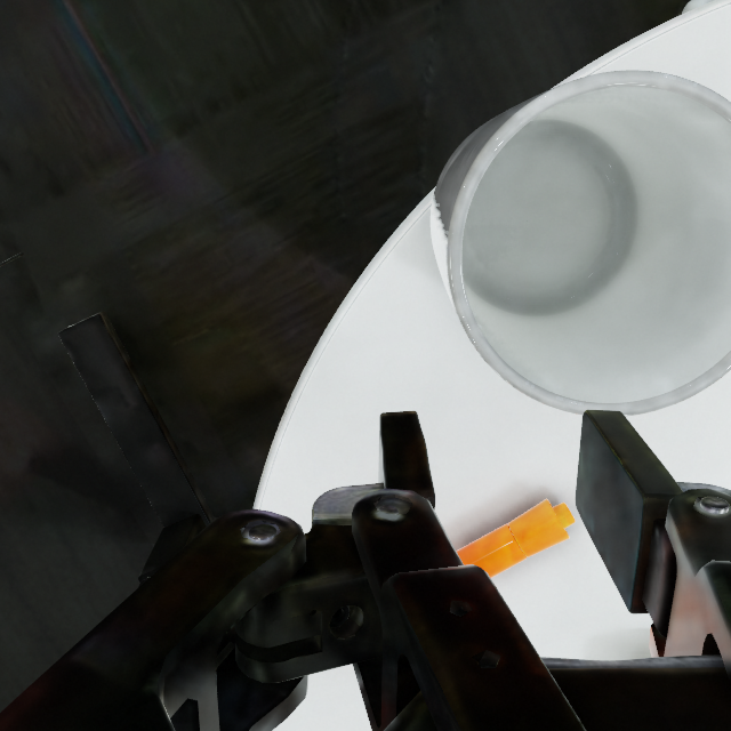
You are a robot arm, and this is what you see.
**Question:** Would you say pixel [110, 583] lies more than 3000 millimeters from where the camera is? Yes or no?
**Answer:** no

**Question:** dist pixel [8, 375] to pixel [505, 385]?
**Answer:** 926 millimeters

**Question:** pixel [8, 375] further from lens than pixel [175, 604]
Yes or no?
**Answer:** yes

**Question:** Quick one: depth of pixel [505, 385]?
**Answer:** 362 millimeters

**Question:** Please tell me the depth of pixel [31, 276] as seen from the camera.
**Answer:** 1097 millimeters

